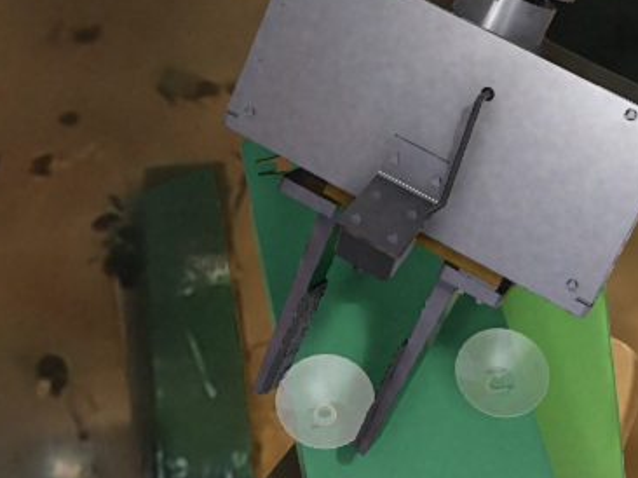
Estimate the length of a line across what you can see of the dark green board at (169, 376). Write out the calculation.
Physical size ≈ 13.8 cm
Edge pixels: (129, 384), (242, 364)
Size in the image = √((242 - 129)² + (384 - 364)²) = 115 px
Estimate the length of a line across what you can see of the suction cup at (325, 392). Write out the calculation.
Physical size ≈ 4.2 cm
Edge pixels: (301, 442), (343, 357)
Size in the image = √((343 - 301)² + (442 - 357)²) = 95 px
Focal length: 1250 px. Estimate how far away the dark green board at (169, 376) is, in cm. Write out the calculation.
Depth = focal length · physical size / size in the image = 1250 · 13.8 / 115 = 150.0 cm
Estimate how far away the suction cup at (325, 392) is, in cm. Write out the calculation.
Depth = focal length · physical size / size in the image = 1250 · 4.2 / 95 = 55.3 cm
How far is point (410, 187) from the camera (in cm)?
48.2
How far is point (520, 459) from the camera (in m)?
0.553
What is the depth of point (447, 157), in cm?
47.8
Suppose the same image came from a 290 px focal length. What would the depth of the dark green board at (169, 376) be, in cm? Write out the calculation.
Depth = focal length · physical size / size in the image = 290 · 13.8 / 115 = 34.8 cm
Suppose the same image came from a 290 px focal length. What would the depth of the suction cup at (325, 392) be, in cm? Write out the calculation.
Depth = focal length · physical size / size in the image = 290 · 4.2 / 95 = 12.8 cm
